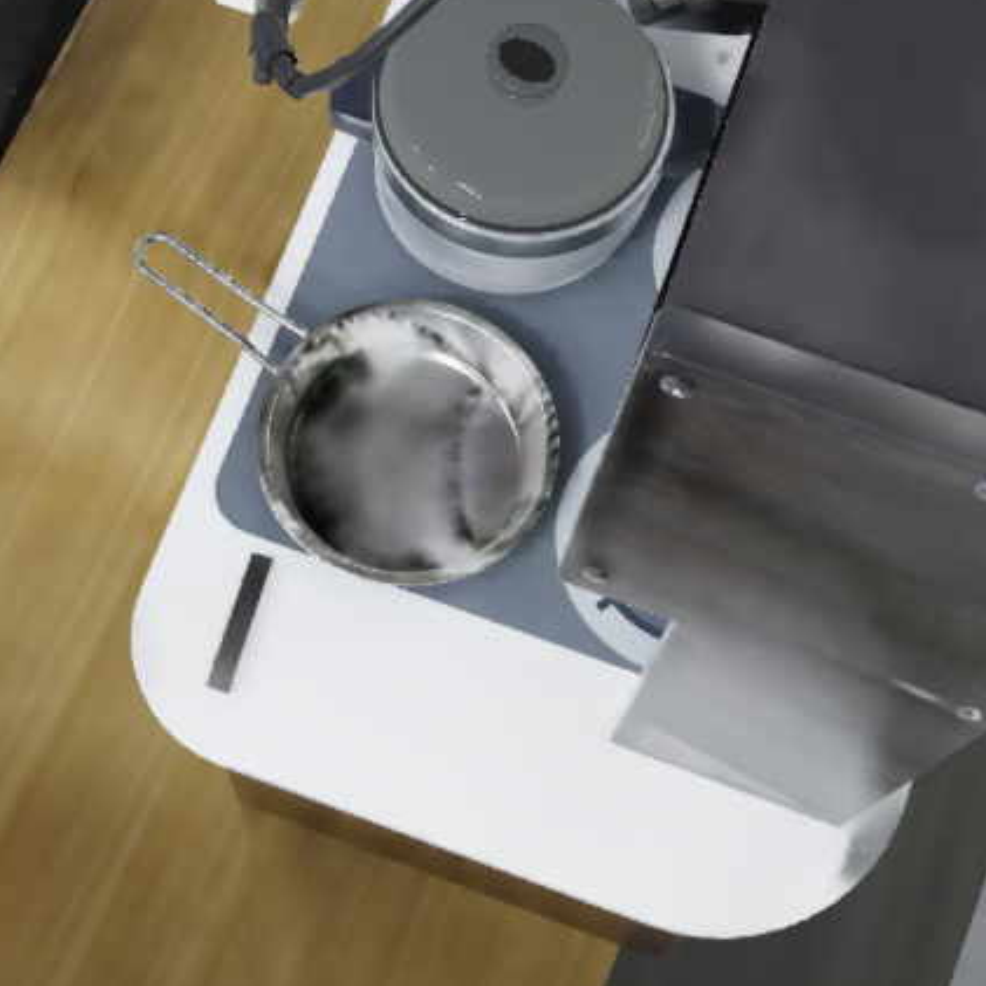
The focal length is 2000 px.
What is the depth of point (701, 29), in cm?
58.4
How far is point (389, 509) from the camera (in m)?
0.820
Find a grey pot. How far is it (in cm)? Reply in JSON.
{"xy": [689, 151], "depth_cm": 81.6}
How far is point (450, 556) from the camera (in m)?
0.814
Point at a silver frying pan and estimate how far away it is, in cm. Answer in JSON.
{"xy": [366, 427], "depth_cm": 83.2}
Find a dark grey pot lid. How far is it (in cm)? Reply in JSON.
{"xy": [579, 115], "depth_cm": 79.6}
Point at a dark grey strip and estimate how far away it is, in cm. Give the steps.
Position in the image: (230, 635)
Endpoints: (216, 690), (262, 555)
Size in pixels = √((262 - 216)² + (690 - 555)²) = 143 px
Physical size ≈ 5.8 cm
Distance = focal length × physical size / size in pixels = 2000 × 5.8 / 143 = 81.1 cm
